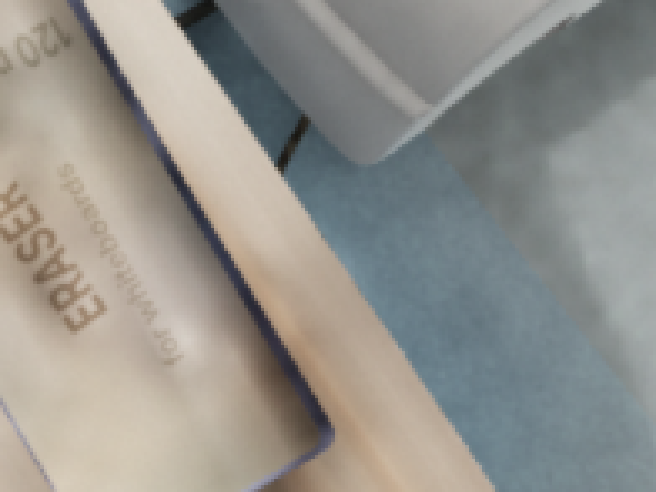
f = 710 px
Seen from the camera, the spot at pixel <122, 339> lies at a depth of 5.3 in.
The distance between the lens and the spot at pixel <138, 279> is 5.4 in.
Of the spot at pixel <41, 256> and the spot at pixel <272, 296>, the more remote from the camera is the spot at pixel <272, 296>.
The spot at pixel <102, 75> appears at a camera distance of 5.6 in.
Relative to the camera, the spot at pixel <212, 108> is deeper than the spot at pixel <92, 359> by 2.3 in.
